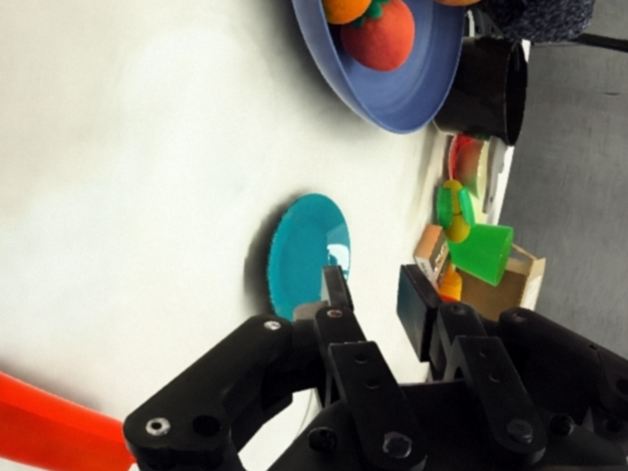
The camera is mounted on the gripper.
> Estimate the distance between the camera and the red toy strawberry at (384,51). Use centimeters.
26.6 cm
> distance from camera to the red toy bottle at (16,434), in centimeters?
13.4 cm
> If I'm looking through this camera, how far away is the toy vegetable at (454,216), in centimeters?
49.8 cm
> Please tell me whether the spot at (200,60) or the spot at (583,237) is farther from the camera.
The spot at (583,237)
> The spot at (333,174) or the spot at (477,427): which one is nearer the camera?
The spot at (477,427)
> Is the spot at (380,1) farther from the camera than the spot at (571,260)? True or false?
False
